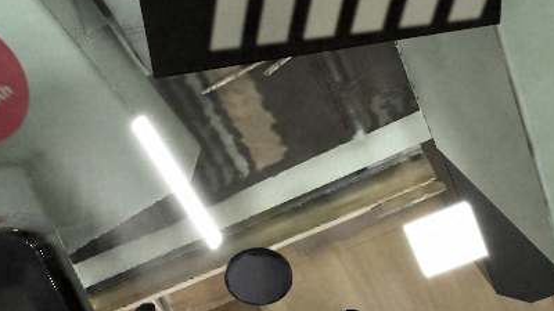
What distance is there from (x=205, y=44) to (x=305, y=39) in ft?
0.06

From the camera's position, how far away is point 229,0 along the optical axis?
7.9cm

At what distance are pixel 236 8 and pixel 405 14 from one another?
0.03 m

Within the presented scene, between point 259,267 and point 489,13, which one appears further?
point 259,267

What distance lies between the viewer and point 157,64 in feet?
0.27

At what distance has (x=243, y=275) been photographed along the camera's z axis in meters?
0.12

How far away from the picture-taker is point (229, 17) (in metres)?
0.08

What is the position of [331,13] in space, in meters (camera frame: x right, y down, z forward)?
(0.010, -0.027, 0.081)

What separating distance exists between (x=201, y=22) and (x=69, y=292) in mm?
88

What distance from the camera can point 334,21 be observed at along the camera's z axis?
3.21 inches

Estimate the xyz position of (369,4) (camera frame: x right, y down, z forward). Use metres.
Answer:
(0.017, -0.028, 0.081)

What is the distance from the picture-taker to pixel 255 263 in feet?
0.41

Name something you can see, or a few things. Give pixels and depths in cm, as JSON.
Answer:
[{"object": "black disc", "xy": [265, 274], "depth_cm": 12.5}]

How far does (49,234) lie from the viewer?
0.380 ft

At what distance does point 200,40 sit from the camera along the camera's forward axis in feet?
0.27

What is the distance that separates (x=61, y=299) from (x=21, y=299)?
11mm

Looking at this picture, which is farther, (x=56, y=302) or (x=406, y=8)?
(x=56, y=302)

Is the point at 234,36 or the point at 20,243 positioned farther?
the point at 20,243
